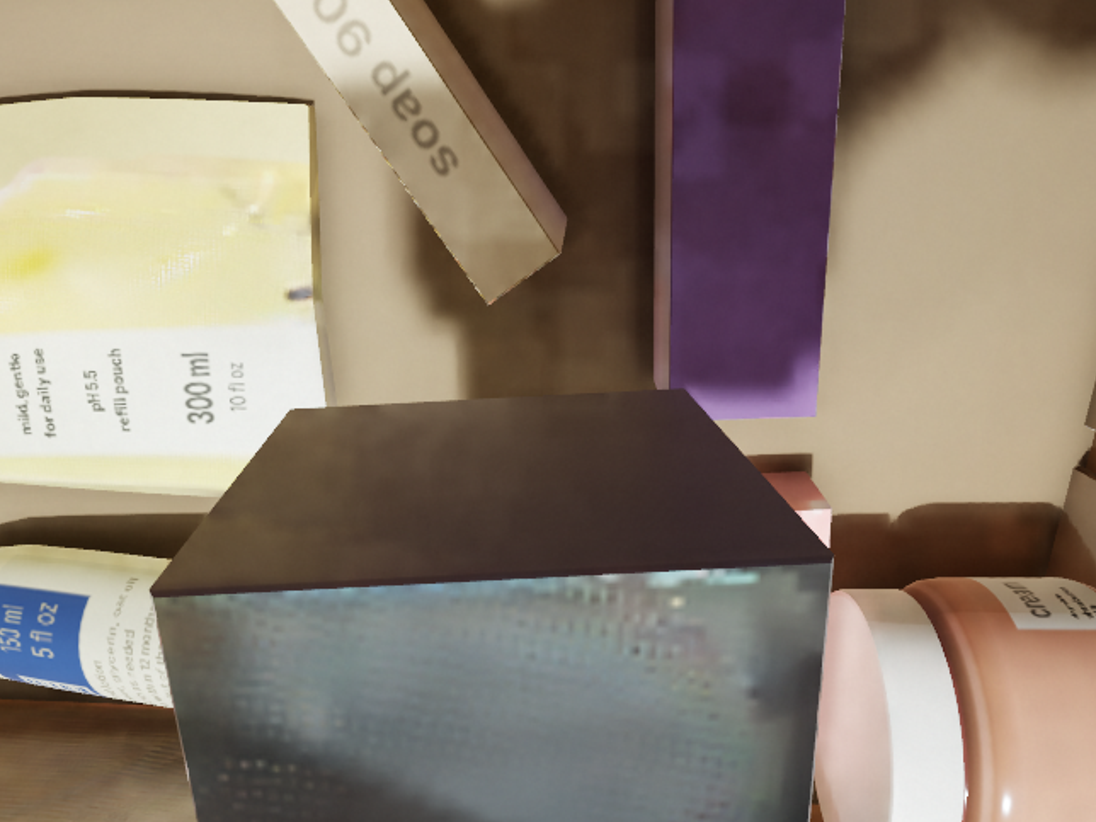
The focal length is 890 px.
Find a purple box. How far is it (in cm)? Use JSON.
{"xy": [768, 135], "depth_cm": 20.6}
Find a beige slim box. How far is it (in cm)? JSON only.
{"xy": [405, 53], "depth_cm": 16.5}
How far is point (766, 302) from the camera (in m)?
0.220
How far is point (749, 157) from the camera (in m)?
0.208
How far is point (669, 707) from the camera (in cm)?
7.0
